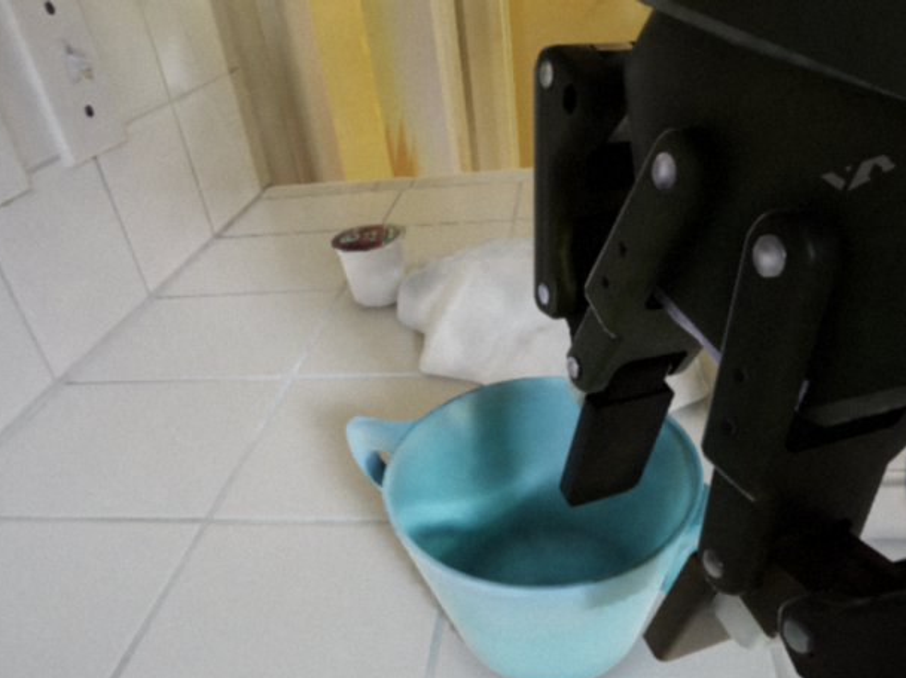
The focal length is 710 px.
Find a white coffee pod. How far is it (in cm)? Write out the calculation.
Pixel: (386, 265)
Opposite edges: (368, 224), (368, 305)
Size in the image = 305 − 224 = 81 px
True size ≈ 5.5 cm
Depth = focal length × true size ÷ size in the image = 710 × 5.5 ÷ 81 = 48.2 cm
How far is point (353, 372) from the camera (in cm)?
40.4
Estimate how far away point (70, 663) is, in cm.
25.7
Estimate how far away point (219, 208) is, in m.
0.626
